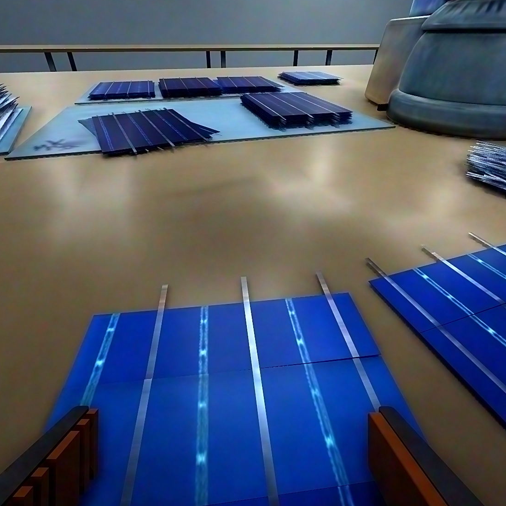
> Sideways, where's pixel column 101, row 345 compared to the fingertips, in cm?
Left 5.1 centimetres
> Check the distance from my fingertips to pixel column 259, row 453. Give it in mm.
Approx. 13 millimetres
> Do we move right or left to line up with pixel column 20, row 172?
Left
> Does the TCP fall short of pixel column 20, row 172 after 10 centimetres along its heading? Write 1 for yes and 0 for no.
1
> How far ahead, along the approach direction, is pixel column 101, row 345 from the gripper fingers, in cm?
Approx. 3.4 centimetres
